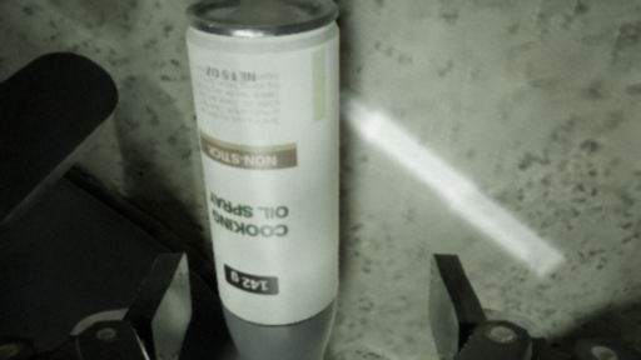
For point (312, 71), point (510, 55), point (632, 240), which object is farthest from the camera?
point (632, 240)

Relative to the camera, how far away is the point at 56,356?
4.87 inches

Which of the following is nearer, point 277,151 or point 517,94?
point 277,151

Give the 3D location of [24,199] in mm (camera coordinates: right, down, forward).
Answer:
(-89, 6, 176)

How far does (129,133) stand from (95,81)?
6.1 centimetres

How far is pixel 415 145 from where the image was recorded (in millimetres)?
243

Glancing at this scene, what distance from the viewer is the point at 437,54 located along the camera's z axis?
0.222m

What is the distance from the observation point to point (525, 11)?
0.683ft

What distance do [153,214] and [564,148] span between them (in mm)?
190

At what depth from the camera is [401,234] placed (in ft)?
0.872

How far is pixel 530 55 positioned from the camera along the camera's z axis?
8.48 inches

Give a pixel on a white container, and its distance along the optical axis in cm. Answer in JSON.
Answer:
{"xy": [278, 205], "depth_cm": 20.8}

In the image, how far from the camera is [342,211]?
26.6 centimetres

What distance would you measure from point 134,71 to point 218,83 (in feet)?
0.264

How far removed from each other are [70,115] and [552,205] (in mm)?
189

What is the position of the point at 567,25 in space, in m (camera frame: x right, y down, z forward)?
(0.088, -0.055, 0.208)

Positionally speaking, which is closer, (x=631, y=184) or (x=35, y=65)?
(x=35, y=65)

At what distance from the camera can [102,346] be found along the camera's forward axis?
0.385 ft
